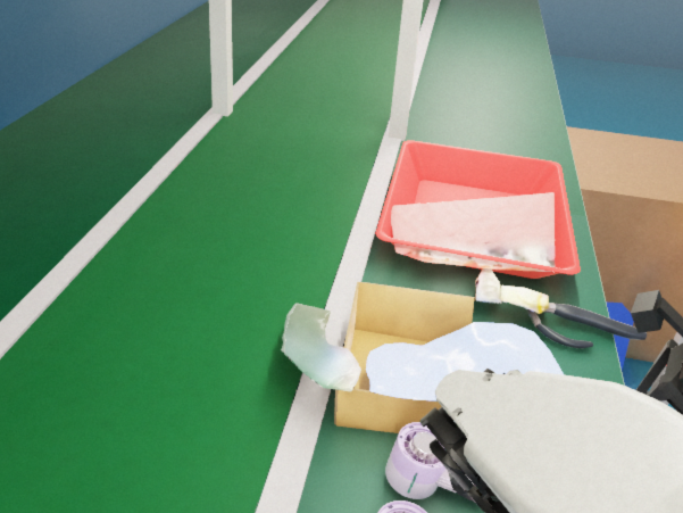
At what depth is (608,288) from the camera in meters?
2.078

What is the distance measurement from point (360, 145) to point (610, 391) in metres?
1.307

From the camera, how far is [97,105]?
173.7 centimetres

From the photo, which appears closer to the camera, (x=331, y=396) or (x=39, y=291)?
(x=331, y=396)

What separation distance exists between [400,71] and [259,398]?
943 mm

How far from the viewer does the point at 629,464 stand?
33.5cm

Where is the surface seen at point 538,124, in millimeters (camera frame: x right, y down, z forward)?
(514, -345, 1827)

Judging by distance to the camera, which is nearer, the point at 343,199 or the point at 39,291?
the point at 39,291

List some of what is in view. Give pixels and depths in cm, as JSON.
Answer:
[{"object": "red crate", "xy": [489, 195], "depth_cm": 145.1}, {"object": "pliers", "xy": [575, 311], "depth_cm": 107.4}, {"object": "translucent pale green wrap", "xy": [314, 354], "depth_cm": 87.3}]

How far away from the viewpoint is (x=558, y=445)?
367mm

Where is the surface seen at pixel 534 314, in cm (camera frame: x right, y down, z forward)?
(29.7, 8.9, 107.4)

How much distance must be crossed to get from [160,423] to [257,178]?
699mm

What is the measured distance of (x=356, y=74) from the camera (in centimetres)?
207.7

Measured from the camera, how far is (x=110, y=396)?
2.932 ft

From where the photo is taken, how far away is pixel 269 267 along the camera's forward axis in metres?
1.170

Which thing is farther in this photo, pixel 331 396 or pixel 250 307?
pixel 250 307

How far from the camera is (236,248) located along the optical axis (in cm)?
121.4

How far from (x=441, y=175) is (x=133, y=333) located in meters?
0.762
